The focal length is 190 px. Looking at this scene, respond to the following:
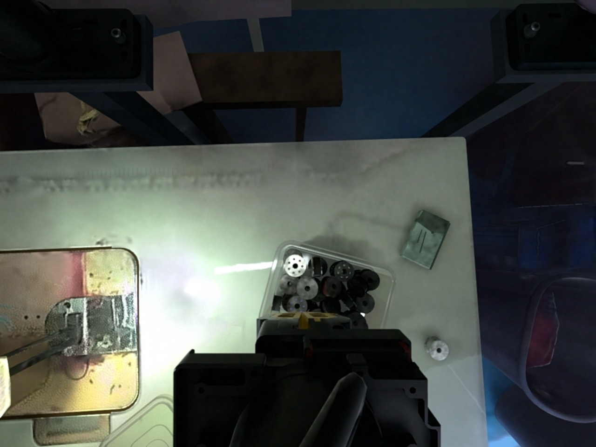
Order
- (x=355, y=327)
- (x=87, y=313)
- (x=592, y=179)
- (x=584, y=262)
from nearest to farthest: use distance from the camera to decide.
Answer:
1. (x=355, y=327)
2. (x=87, y=313)
3. (x=592, y=179)
4. (x=584, y=262)

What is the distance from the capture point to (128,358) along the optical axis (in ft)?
0.680

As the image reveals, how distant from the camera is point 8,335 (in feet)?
0.676

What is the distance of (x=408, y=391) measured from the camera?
2.83 inches

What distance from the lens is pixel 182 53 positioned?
48.1cm

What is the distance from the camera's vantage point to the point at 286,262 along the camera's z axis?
187mm

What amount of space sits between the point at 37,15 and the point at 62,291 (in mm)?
272

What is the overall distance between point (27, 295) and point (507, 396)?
5.486ft

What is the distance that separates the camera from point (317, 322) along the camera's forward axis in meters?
0.109

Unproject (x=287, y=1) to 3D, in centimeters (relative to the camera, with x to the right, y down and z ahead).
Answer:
(-2.6, -58.4, 49.9)

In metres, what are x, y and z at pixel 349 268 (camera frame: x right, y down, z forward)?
(0.054, 0.047, 0.198)

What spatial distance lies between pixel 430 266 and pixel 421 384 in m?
0.173

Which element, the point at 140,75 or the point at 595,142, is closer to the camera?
the point at 140,75

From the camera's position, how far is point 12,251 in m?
0.210

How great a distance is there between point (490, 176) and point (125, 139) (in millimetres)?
1502

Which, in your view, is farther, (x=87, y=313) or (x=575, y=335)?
(x=575, y=335)

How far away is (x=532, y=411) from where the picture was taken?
825mm
